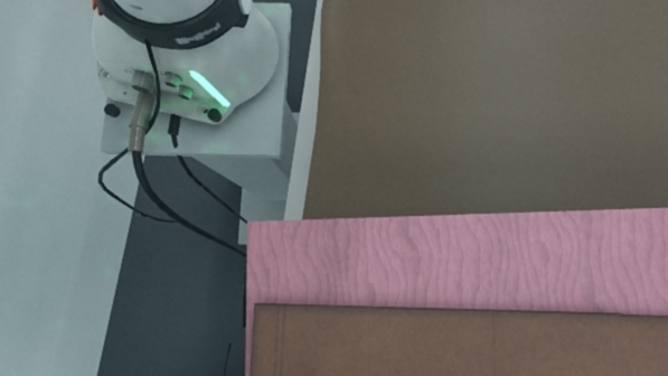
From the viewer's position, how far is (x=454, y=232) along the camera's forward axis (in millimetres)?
224

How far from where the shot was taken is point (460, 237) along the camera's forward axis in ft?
0.732

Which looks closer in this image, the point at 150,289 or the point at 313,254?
the point at 313,254

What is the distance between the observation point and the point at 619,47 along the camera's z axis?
13.59 inches

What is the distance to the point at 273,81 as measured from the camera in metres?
0.483

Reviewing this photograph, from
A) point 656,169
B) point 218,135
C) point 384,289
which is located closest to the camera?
point 384,289

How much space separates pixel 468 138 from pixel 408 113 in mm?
60

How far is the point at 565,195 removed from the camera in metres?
0.323

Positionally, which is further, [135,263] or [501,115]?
[135,263]

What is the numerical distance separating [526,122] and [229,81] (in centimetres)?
31.4

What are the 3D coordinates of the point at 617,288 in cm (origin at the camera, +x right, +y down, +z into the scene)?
(16.9, 6.0, 21.0)

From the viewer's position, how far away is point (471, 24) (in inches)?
14.23

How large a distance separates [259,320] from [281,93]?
0.328m

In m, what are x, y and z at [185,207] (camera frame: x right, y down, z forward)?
(-0.435, 0.061, 1.104)

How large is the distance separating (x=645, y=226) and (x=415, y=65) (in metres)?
0.229

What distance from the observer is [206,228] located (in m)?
1.088

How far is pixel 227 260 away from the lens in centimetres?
106.7
